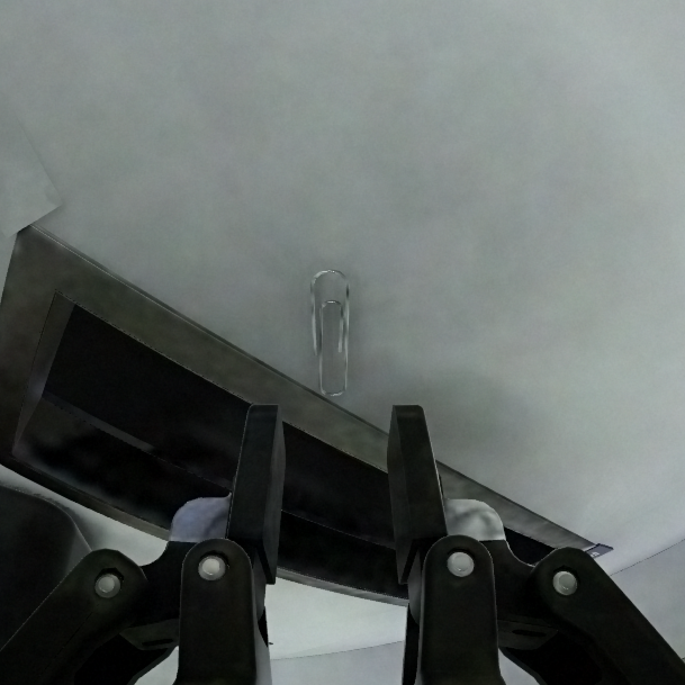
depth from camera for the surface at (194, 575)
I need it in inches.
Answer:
2.4 inches
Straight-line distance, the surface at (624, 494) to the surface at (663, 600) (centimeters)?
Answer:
18.3 centimeters
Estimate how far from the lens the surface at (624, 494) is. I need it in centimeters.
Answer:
20.0 centimeters
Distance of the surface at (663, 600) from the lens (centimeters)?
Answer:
25.9 centimeters
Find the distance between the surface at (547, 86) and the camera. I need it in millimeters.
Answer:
78 millimeters
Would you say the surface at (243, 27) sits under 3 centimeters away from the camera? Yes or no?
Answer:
no
